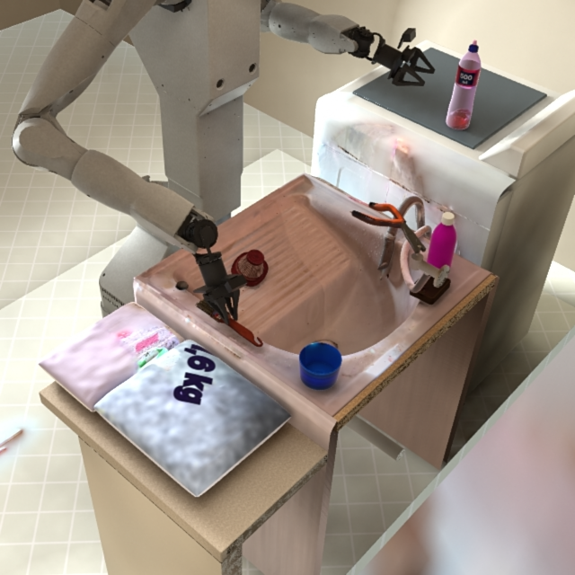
<question>So how far away from us is the red cone filter at (255, 270) in this picture? Use m. Tell me briefly.</question>
<answer>Around 2.16 m.</answer>
<question>Check the photo: how much farther is point (336, 301) than the blue tub at (314, 358)? Use m. Tell me briefly.</question>
<answer>Point (336, 301) sits 0.43 m further back.</answer>
<question>Next, the distance between the blue tub at (314, 358) and the paintbrush at (237, 328). Use m. Tell me briefly.</question>
<answer>That's roughly 0.20 m.</answer>
<question>how far is it the red cone filter at (255, 270) to the pink plastic bottle at (465, 104)
Use m. Tell me briefly.</question>
<answer>Somewhere around 0.76 m.</answer>
<question>What is the Euclidean distance between point (537, 71) and point (341, 28)? Use m. Tell me briefly.</question>
<answer>1.12 m or so.</answer>
<question>I'd like to know which is nearer the camera: point (537, 71) or point (341, 28). Tell me briefly.</question>
<answer>Pretty sure it's point (341, 28).</answer>
